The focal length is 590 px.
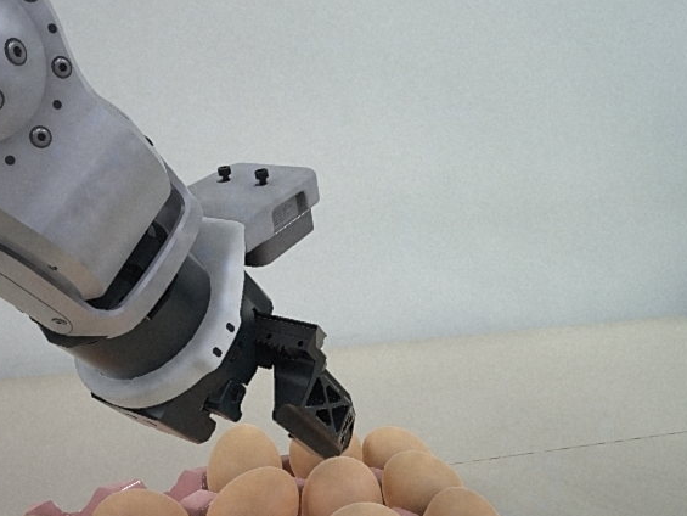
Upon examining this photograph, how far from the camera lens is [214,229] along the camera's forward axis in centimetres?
22.0

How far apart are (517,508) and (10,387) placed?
23.67 inches

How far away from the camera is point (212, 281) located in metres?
0.210

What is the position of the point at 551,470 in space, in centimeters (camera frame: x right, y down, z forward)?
(15.1, 15.3, 42.8)

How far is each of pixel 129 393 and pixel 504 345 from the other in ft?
2.188

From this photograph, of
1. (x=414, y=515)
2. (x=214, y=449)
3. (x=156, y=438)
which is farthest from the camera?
(x=156, y=438)

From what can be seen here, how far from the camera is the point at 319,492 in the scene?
30.3 cm

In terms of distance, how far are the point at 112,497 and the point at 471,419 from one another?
33.4 cm

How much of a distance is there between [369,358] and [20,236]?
0.644 metres

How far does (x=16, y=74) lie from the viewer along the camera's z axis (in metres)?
0.128

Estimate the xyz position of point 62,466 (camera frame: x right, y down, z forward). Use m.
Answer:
(-0.221, 0.164, 0.486)

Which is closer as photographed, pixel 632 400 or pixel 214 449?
pixel 214 449

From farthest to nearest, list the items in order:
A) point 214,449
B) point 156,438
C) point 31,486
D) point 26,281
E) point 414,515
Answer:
1. point 156,438
2. point 31,486
3. point 214,449
4. point 414,515
5. point 26,281

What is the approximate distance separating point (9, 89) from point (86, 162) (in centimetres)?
2.6

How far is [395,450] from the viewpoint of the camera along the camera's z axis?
0.355 meters

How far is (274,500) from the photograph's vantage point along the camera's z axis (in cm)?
29.3

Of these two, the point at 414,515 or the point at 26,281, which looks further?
the point at 414,515

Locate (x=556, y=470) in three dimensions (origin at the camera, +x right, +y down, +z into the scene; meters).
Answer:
(0.155, 0.153, 0.428)

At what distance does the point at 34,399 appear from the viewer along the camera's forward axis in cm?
66.4

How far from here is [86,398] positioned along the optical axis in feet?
2.159

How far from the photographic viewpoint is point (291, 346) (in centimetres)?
21.6

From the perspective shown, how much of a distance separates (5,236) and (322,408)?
129 mm

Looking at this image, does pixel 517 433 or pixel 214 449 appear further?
pixel 517 433
